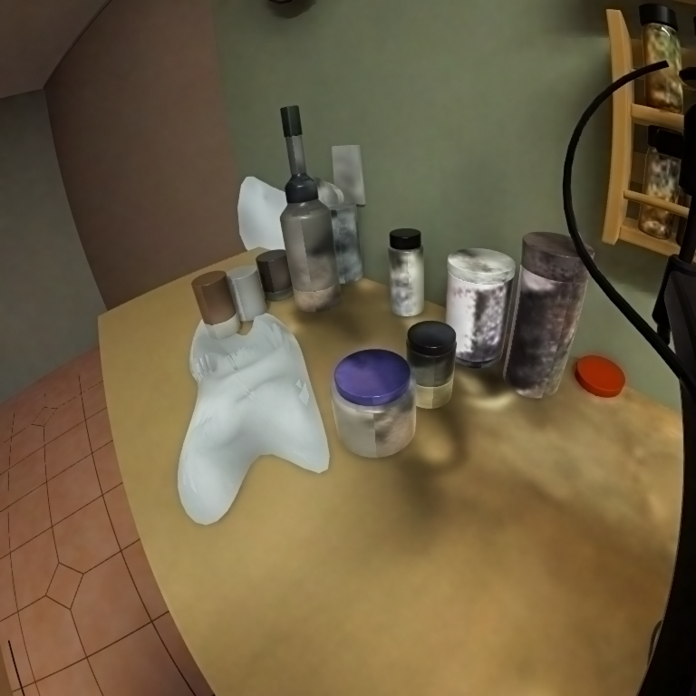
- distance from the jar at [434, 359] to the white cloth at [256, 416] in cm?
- 20.4 cm
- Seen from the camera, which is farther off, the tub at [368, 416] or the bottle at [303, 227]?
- the bottle
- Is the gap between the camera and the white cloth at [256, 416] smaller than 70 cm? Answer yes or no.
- yes
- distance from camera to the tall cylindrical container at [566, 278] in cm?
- 27.8 cm
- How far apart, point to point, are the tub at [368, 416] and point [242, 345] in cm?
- 29.8 cm
